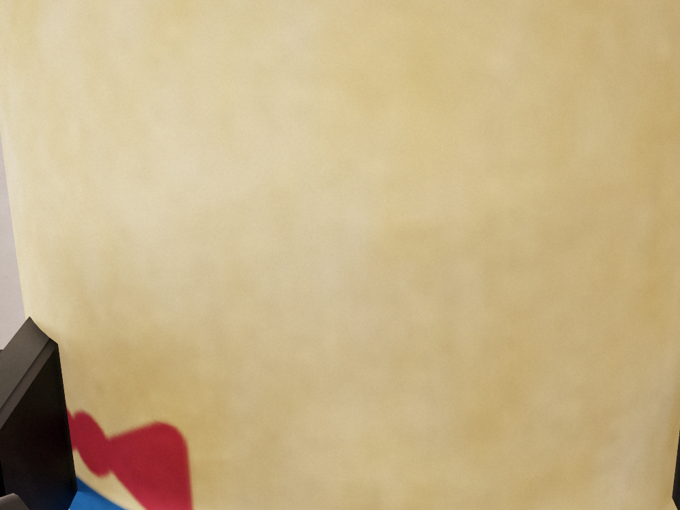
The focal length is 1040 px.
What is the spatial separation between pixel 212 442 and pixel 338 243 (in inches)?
1.19

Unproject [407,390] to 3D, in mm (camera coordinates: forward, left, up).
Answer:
(113, -7, -15)

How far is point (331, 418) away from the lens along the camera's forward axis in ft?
0.378

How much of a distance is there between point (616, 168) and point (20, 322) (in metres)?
0.209

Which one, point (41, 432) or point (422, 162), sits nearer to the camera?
point (422, 162)

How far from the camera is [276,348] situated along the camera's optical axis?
0.114 meters

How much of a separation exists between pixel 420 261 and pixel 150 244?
31 mm

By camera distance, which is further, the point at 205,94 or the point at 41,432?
the point at 41,432

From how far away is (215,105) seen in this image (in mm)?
107

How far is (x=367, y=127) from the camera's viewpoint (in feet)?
0.340

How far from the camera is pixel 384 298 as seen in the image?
0.360 ft

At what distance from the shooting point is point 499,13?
102 mm

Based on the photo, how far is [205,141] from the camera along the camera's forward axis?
10.9 centimetres

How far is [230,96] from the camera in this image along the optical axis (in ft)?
0.347

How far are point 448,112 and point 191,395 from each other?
0.045 metres

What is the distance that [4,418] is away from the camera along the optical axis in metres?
0.116

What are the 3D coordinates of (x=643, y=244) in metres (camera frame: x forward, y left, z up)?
(0.115, -0.034, 0.001)

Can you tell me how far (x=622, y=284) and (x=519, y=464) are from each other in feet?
0.078

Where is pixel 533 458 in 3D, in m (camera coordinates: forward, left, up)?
(0.118, -0.022, -0.023)

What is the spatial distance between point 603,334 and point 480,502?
24 mm
